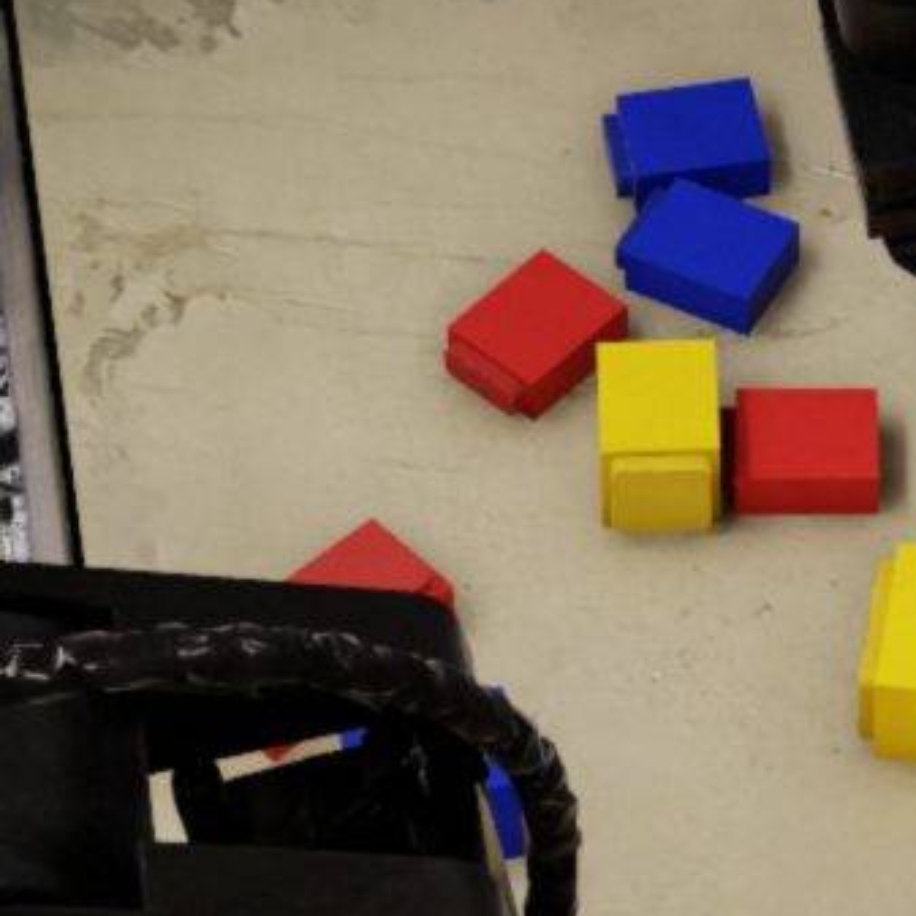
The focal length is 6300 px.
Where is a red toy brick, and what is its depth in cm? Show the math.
Position in the image: (528, 322)
Opposite edges: (470, 390), (596, 285)
Span in the image = √((596 − 470)² + (390 − 285)²) = 164 px
Physical span ≈ 4.6 cm
Depth = focal length × physical span / span in the image = 6300 × 4.6 / 164 = 176.7 cm
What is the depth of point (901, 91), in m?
1.636
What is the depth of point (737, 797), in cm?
164.9
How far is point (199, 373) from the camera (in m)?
1.733
